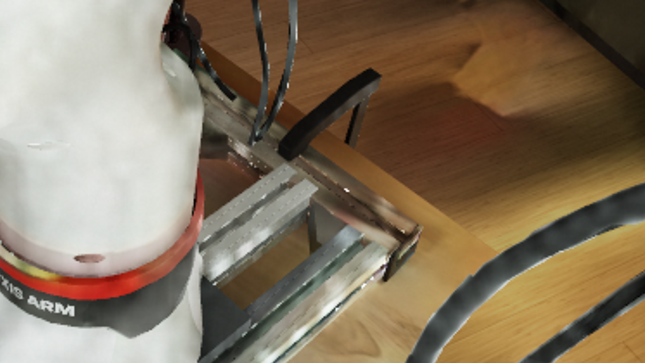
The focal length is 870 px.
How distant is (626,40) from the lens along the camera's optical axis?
2.146 meters

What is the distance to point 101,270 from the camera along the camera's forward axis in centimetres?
42.2

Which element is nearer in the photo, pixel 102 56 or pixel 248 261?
pixel 102 56

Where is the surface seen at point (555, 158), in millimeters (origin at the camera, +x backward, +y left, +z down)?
(-2031, -524, -54)

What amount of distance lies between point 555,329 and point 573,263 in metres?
0.178

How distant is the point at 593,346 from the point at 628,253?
26.9cm

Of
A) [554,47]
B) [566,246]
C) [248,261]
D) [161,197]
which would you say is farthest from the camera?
[554,47]

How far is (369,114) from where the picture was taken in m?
2.029

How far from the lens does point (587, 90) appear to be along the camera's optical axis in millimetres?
2219

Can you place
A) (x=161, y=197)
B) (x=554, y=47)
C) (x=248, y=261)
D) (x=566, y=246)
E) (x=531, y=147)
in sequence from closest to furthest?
(x=566, y=246), (x=161, y=197), (x=248, y=261), (x=531, y=147), (x=554, y=47)

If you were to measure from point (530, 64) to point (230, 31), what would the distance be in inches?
29.93

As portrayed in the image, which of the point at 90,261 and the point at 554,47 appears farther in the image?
the point at 554,47

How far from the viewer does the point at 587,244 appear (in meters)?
1.865

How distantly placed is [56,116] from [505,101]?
75.92 inches

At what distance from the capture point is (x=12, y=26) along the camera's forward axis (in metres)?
0.233

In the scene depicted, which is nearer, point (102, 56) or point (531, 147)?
point (102, 56)

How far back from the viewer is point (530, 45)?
2.311 meters

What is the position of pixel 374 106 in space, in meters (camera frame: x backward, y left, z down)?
(-2.052, -0.120, -0.176)

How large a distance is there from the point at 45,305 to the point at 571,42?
2.117 meters

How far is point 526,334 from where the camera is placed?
5.520 ft

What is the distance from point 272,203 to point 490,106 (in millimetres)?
1518

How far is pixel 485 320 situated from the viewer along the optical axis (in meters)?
1.687

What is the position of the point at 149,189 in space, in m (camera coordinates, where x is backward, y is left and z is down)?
(-0.393, 0.079, 0.004)
